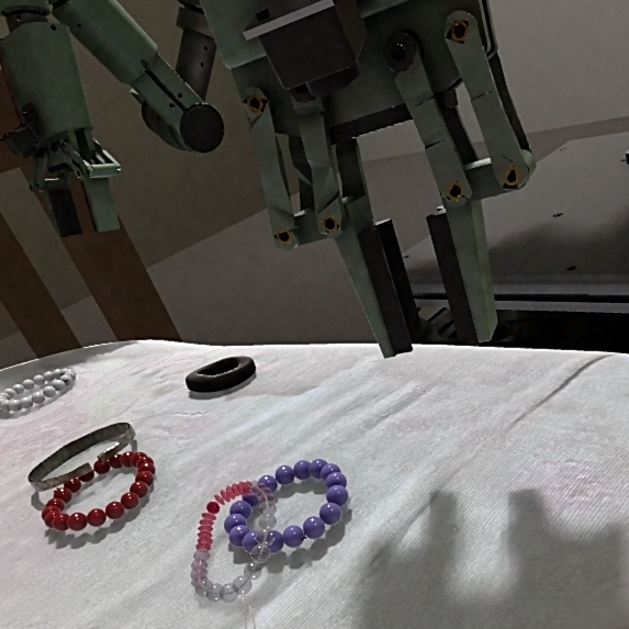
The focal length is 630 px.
### How long would a straight line from the metal cuff bangle at (109, 433) to the light grey bead bracelet at (57, 374) be? (in millimeters) Just the number.
206

### Find the distance between the purple bead bracelet at (295, 532) and the camera. (in millimeters) Just the number.
253

### Please determine whether the light grey bead bracelet at (57, 374) is closer to the camera than the spot at (136, 58). Reply YES or NO.
YES

### Which is the closer of the two, the red bead bracelet at (144, 462) or the thick dark ring at (213, 382)?
red bead bracelet

### Distance of the spot at (347, 462) from the lens? (in millimeters) Just the number.
302

### Tell me how far into the scene the metal cuff bangle at (109, 433) sits, measured from the camera. (in millimeters) Just the number.
421

### Any idea how far the spot at (245, 518) is from the purple bead bracelet at (295, 532)? (in millimeters) Just the number.
34

### Which is nearest the camera out of the spot at (330, 68) and the spot at (430, 296)?
spot at (330, 68)

